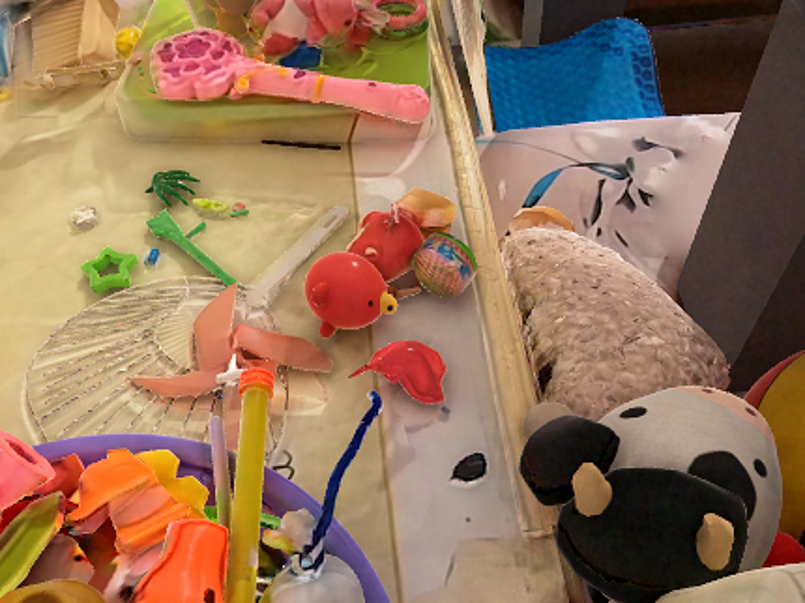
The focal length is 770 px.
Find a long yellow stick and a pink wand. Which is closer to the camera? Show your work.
Long yellow stick: pixel (240, 568), depth ≈ 38.9 cm
Pink wand: pixel (186, 70), depth ≈ 71.6 cm
Comparison: 38.9 < 71.6
Closer: long yellow stick
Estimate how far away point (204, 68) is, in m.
0.717
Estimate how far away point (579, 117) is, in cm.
119.5
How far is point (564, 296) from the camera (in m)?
0.628
